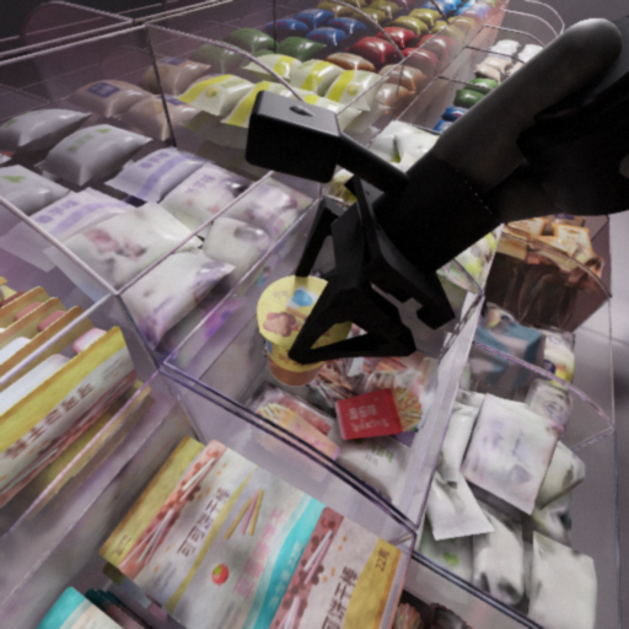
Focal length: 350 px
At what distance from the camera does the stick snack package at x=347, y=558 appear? 29.5 centimetres
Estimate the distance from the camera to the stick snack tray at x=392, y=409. 44.9 centimetres
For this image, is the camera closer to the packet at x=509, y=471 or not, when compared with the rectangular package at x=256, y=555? no
